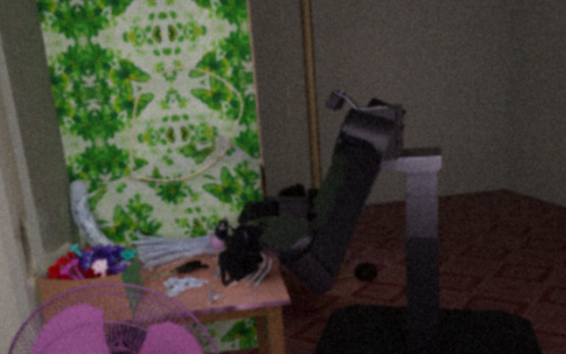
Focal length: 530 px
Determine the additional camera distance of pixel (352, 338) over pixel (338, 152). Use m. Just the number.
0.409

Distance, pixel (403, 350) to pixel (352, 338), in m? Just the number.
0.163

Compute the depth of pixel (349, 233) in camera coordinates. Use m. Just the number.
0.978

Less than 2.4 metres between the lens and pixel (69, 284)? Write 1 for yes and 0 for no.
1

